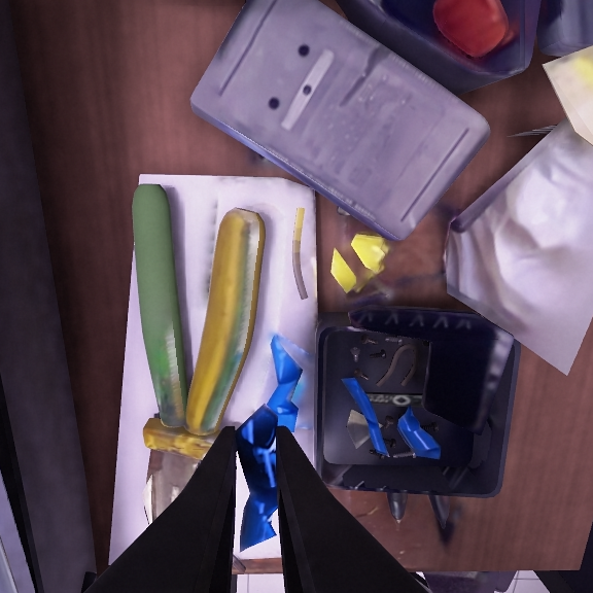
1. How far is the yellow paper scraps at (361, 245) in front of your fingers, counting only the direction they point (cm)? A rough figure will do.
11 centimeters
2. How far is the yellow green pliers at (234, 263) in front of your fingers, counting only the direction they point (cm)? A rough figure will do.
7 centimeters
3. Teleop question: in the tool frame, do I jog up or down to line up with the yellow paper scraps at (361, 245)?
up
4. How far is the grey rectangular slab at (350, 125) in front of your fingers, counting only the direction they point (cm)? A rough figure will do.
10 centimeters
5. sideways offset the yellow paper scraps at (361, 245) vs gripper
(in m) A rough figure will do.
right: 0.06 meters
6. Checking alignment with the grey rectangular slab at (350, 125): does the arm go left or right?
right
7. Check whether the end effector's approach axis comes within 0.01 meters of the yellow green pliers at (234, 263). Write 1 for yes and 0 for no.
0
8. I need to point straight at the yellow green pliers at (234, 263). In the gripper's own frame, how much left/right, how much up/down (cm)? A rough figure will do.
left: 1 centimeter / up: 3 centimeters
